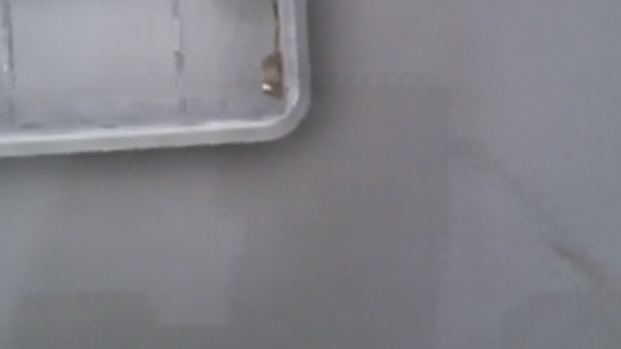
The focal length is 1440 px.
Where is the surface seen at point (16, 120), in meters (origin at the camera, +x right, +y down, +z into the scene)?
(-0.037, -0.007, 0.181)

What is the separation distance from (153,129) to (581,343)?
0.200 ft

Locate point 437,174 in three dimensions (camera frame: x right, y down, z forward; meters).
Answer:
(0.016, 0.000, 0.186)

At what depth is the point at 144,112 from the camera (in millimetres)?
181

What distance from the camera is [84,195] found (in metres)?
0.186

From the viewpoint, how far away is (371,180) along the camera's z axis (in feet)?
0.611

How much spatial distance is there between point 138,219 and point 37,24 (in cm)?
2.8

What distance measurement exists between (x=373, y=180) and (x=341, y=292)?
1.5cm

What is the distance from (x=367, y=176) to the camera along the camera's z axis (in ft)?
0.611

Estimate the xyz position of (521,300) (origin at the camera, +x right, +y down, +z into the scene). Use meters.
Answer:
(0.027, 0.016, 0.185)

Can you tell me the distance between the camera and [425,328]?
185mm

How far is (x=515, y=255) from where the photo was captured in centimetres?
18.6

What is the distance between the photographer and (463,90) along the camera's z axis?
0.187m

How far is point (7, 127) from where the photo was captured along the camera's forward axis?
0.180 m

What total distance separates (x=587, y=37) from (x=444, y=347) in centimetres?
4.4

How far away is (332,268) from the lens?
0.186m

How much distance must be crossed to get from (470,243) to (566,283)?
0.044 ft
